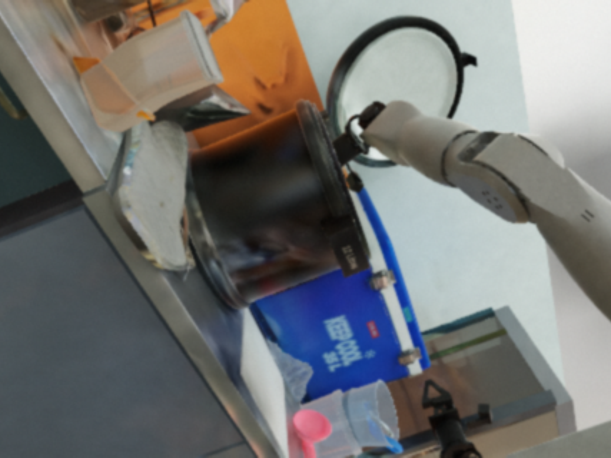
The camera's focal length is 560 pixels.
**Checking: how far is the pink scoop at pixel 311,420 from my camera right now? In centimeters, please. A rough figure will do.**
143

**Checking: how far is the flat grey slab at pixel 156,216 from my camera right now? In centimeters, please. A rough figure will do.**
85

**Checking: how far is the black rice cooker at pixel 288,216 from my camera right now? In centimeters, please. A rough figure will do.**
107

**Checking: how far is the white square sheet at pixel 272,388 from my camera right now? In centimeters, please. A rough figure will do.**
130

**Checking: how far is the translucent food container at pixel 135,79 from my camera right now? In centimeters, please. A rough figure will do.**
82

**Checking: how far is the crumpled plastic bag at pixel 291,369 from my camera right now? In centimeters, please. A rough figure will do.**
148

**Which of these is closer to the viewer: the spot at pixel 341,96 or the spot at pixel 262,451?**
spot at pixel 262,451

